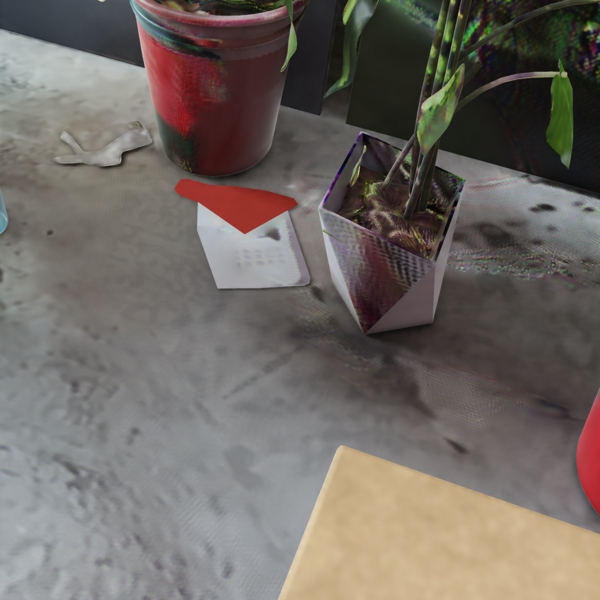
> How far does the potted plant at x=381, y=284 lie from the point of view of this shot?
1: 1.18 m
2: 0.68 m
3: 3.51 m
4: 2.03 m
1
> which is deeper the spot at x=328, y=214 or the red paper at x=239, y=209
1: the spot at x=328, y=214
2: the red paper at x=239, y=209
2
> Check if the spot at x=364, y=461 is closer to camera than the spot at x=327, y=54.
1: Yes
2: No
1
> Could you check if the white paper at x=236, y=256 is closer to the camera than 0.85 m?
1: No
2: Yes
1
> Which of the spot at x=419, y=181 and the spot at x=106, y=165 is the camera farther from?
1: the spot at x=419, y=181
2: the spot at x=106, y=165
2
